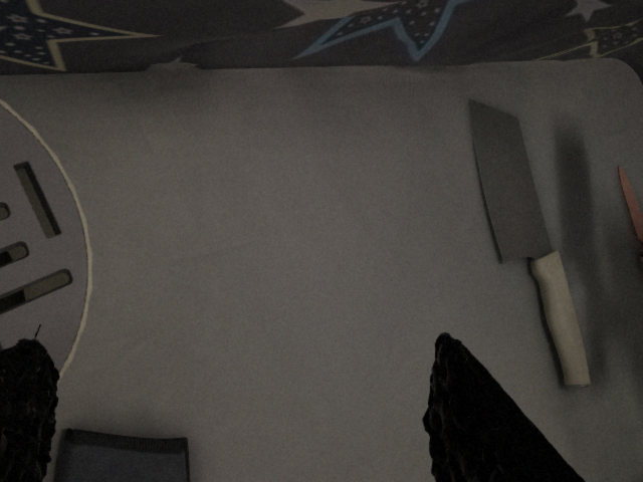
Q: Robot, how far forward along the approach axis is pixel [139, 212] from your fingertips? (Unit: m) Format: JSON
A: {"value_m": 0.27}
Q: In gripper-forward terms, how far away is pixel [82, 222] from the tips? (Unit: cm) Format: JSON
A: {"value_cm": 10}
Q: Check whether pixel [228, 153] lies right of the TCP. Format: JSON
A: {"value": false}
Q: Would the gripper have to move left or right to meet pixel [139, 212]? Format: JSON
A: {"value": "left"}
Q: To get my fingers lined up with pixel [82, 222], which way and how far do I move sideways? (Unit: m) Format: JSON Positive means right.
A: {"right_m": -0.06}
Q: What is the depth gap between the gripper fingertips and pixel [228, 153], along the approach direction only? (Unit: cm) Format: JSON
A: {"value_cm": 33}
